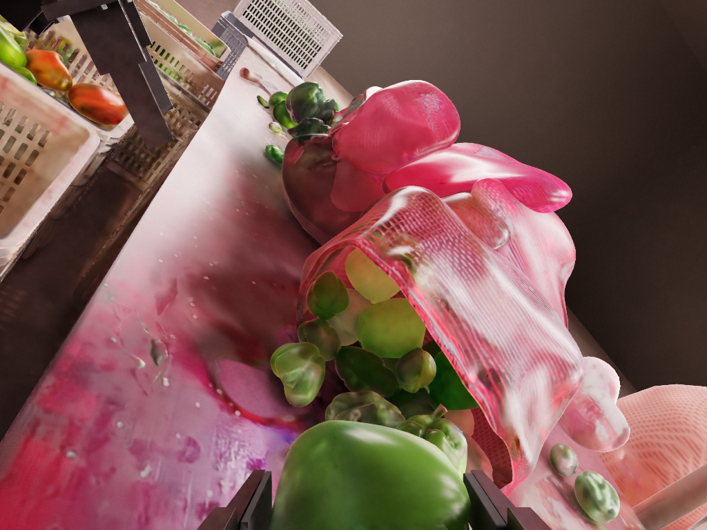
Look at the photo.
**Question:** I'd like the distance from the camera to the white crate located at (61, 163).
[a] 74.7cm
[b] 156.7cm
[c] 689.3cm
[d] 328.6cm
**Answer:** a

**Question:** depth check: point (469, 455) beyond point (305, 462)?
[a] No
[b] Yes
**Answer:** b

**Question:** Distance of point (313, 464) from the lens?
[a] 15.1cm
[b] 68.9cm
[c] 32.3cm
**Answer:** a

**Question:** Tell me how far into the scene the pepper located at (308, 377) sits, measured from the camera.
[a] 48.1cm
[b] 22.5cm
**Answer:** a

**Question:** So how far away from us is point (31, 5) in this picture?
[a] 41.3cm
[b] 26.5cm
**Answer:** b

